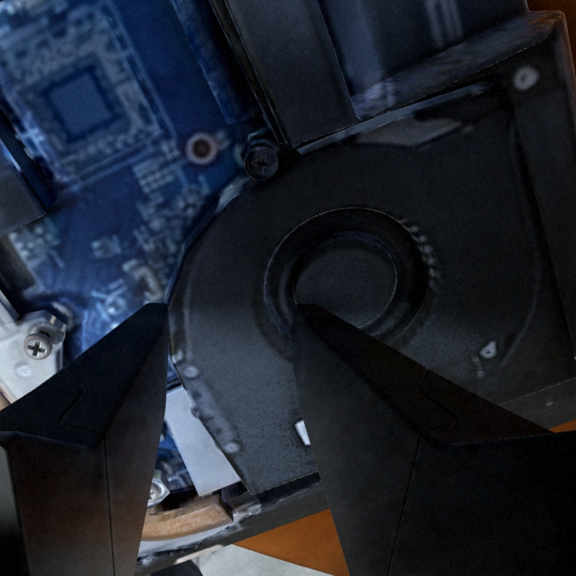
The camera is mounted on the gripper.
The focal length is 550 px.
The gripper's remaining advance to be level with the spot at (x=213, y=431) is 0.009 m.
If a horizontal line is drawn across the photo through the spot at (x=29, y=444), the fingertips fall above it.
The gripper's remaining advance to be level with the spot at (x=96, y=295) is 0.017 m.
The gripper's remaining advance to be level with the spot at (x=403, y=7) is 0.024 m.
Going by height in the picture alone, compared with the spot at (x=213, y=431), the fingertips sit higher.
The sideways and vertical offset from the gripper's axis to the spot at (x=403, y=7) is 0.035 m right and 0.059 m up.
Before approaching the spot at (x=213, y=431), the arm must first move 0.003 m left and 0.034 m down.
